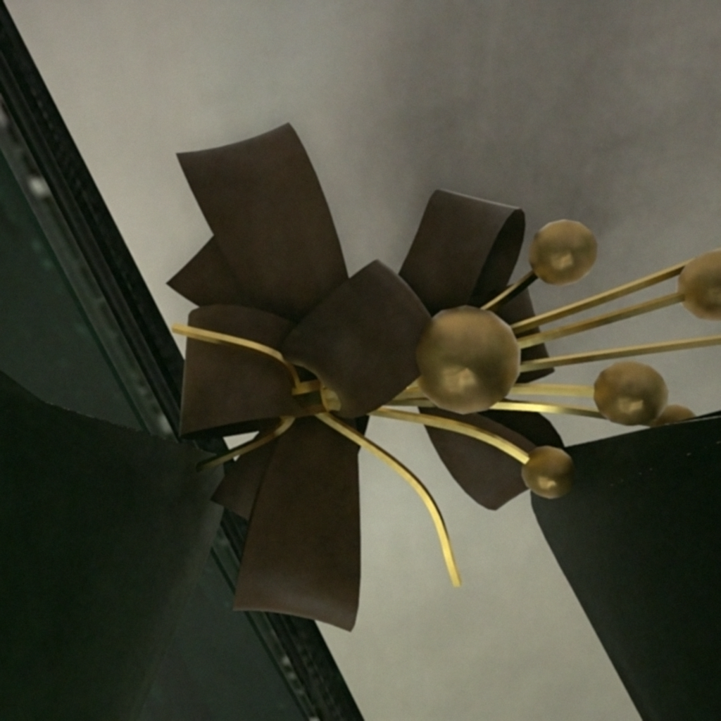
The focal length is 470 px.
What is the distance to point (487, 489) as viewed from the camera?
0.094 m

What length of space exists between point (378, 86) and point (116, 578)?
0.394 ft

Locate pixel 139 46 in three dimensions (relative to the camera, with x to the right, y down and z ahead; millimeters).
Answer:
(-56, -80, 119)

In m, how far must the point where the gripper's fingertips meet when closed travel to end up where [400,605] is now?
0.095

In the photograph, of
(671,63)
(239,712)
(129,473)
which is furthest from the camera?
(239,712)

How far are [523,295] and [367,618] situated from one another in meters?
0.136

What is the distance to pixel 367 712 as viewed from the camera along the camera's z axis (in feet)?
0.605

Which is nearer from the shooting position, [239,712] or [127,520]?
[127,520]

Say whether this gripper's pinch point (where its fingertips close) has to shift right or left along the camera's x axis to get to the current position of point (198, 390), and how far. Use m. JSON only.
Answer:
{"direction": "left", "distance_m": 0.032}

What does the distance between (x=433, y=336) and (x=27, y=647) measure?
0.185ft

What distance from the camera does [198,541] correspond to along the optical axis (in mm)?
90

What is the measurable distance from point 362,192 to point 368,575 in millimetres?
127

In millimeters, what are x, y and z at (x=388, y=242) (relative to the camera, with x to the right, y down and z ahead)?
(8, -33, 131)

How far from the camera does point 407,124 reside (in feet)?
0.400

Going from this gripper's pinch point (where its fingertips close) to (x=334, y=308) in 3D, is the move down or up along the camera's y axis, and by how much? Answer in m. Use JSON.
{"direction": "up", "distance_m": 0.027}

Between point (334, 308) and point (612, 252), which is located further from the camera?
point (612, 252)

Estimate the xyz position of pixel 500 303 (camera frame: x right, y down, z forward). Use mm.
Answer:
(22, -9, 74)

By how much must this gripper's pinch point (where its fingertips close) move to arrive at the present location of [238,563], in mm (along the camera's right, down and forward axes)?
(-47, 53, 64)

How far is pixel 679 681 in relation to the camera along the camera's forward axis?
5.9 centimetres

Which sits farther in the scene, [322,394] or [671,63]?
[671,63]

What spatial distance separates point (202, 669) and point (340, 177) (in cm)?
18.4

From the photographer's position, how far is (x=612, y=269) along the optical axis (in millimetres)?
131

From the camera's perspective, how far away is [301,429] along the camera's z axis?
3.53 inches

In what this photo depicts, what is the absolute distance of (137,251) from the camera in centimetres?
13.5

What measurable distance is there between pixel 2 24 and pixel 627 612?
209 millimetres

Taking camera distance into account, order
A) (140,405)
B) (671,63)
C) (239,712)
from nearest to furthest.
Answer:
(671,63) < (140,405) < (239,712)

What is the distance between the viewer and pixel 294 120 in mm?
123
